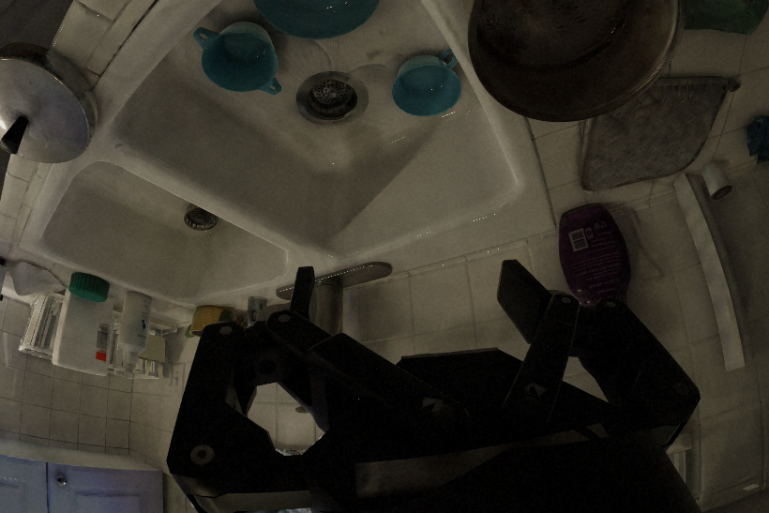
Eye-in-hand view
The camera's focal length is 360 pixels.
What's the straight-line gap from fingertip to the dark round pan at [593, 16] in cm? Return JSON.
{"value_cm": 25.0}
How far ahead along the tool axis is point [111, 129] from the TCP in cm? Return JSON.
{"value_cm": 21.4}
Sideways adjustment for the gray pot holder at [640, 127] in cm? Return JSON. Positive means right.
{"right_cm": 29.3}
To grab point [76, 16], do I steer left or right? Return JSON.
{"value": "left"}
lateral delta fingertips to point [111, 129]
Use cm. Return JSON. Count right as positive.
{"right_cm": -28.4}
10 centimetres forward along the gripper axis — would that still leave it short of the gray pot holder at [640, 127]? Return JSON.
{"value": true}
